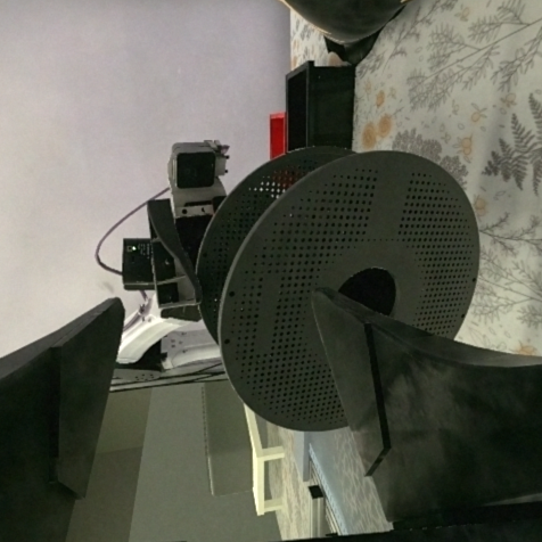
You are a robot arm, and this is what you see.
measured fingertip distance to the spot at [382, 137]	40.6 cm
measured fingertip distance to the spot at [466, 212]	18.7 cm
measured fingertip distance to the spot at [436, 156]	32.9 cm
